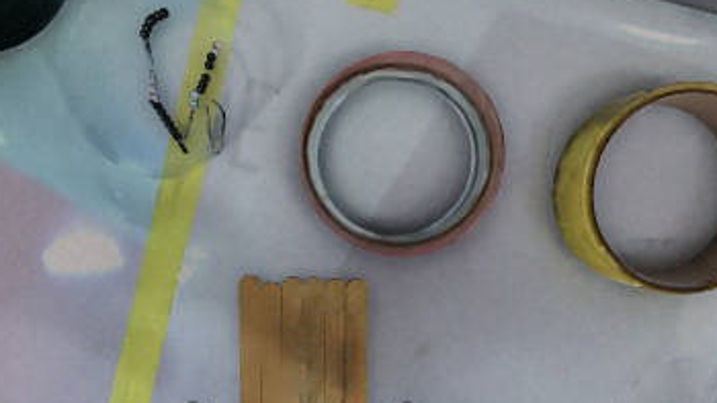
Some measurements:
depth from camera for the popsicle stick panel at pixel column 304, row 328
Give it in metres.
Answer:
0.151 metres.
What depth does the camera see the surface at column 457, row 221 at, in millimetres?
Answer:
149 millimetres.
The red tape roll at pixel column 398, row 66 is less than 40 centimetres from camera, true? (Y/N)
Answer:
Y.
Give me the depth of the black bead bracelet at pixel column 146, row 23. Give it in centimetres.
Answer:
13.8 centimetres.
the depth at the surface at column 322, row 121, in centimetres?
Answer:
14.0 centimetres.
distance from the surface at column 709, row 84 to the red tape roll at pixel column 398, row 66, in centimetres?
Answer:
12.1 centimetres.
